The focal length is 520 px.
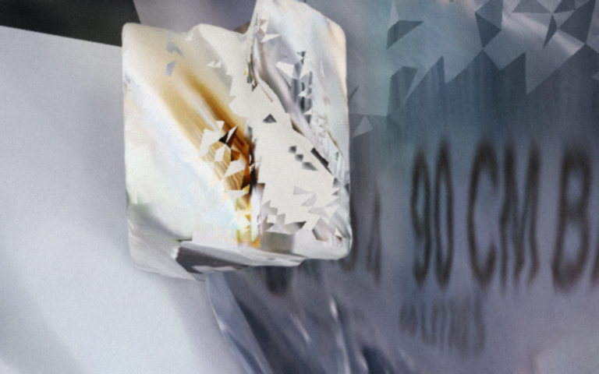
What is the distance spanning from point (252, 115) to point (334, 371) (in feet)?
0.607

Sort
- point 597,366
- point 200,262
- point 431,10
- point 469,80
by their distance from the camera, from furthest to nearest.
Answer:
point 200,262 → point 431,10 → point 469,80 → point 597,366

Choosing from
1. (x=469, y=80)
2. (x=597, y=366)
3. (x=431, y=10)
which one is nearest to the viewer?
(x=597, y=366)

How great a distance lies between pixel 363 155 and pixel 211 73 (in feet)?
0.388

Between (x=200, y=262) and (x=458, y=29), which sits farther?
(x=200, y=262)

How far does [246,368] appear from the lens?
451 millimetres

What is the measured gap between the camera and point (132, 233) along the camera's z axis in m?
0.331

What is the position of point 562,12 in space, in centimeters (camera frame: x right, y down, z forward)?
(13.8, -9.2, 27.1)

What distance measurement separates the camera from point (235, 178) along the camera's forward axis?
32.6 centimetres

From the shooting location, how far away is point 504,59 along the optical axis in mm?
282

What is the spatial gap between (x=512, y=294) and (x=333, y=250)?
9.9 cm

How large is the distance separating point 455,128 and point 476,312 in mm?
103

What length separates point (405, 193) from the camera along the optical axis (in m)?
0.304

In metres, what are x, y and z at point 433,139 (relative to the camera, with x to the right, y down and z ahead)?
(0.077, -0.028, 0.297)

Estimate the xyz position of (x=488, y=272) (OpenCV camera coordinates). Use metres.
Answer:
(0.103, 0.046, 0.281)

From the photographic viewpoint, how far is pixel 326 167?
0.308 metres

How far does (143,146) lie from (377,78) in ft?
0.506

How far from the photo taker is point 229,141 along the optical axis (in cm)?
33.3

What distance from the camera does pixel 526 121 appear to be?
0.270 m

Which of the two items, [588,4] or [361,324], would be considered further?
[361,324]

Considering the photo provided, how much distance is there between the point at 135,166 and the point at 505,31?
9.11 inches

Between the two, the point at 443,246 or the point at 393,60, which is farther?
the point at 393,60

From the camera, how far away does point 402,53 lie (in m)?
0.319
